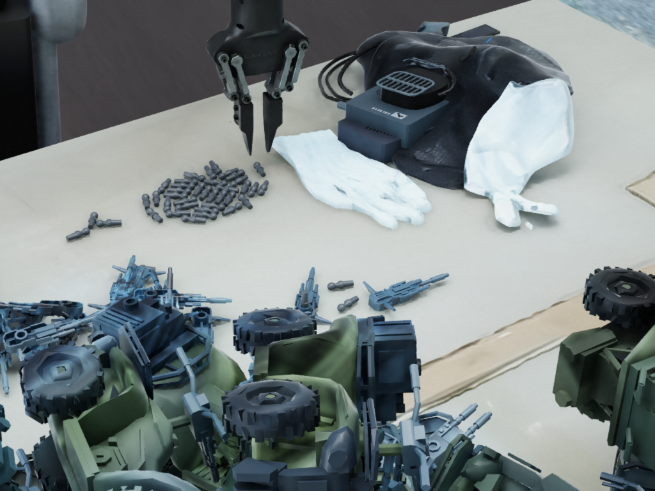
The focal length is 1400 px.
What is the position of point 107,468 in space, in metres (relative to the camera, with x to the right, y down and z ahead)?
(-0.114, 0.116, 0.725)

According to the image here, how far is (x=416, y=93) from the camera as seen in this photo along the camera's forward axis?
4.499 ft

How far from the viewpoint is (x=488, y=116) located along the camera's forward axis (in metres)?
1.347

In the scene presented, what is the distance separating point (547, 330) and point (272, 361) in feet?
1.588

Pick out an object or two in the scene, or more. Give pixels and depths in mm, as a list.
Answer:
- toy gun (122, 289): 1155 mm
- white glove (500, 159): 1337 mm
- green toy vehicle (329, 399): 670 mm

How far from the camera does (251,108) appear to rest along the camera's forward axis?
130.9 centimetres

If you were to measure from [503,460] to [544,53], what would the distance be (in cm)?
89.5

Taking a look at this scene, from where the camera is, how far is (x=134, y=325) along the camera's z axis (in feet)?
2.860

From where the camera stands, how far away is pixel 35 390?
735 millimetres

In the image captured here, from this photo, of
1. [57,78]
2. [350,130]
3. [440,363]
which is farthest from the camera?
[57,78]

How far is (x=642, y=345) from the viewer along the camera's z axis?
0.744 metres

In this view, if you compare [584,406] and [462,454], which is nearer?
[462,454]

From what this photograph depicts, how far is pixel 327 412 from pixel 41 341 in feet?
1.543

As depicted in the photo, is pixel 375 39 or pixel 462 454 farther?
pixel 375 39

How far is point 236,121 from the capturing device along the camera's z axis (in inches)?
52.23

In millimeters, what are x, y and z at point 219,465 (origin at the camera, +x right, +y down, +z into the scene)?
(-68, 137, 874)

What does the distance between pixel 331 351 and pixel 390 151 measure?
65.6 cm

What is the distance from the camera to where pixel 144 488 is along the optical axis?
2.282 feet
